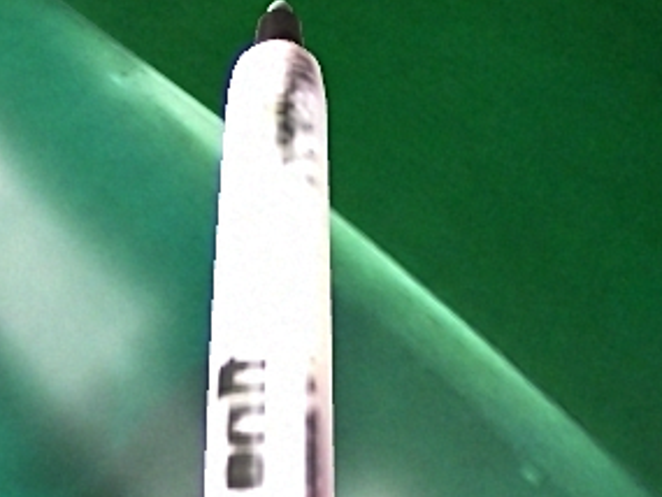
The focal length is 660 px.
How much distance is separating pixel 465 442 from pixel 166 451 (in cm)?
7.7

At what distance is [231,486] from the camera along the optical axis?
73 mm

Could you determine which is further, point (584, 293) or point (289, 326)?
point (584, 293)

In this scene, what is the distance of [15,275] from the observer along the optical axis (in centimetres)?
18.0

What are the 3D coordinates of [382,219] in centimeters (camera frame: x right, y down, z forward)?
(1.5, -0.9, 19.5)

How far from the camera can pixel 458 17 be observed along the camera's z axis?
0.236 metres

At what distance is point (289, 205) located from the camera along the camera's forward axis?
0.091m

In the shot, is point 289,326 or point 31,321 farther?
point 31,321

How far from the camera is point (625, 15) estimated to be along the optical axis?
0.806 feet

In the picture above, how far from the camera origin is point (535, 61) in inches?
8.98

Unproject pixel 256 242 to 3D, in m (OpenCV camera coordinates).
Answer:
(-0.010, -0.001, 0.088)

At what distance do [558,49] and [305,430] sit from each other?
20.3cm

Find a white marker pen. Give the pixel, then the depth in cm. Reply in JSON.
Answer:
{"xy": [268, 242], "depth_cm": 8.7}

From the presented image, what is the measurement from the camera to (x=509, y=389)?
0.562 feet

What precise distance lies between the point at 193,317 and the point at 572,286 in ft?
0.360

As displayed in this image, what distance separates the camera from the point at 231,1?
23.4 cm
